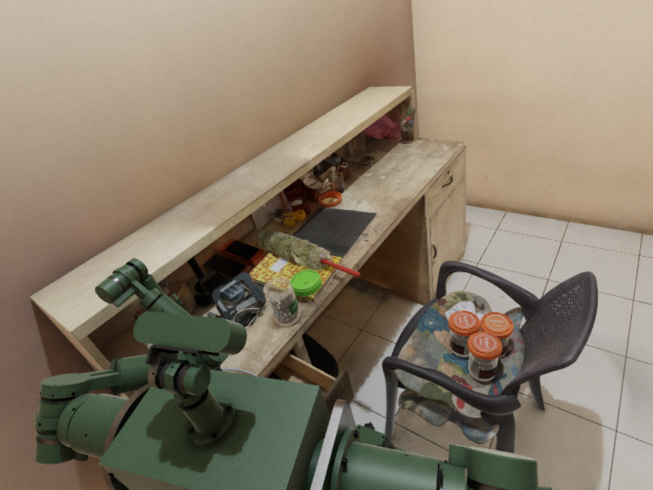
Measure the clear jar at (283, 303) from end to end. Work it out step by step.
Actual span ≈ 16.6 cm
Edges: (273, 278), (291, 324)
Apparent span = sqrt((291 - 273)^2 + (324 - 278)^2) = 49 px
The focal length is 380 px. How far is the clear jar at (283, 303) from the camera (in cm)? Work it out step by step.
Distance = focal length * actual span / apparent span = 380 * 16.6 / 49 = 128.7 cm
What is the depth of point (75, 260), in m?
1.223
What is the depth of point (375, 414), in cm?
182.1
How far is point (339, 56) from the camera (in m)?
1.999
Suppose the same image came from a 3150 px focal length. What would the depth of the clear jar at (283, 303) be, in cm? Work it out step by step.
Distance = focal length * actual span / apparent span = 3150 * 16.6 / 49 = 1067.1 cm
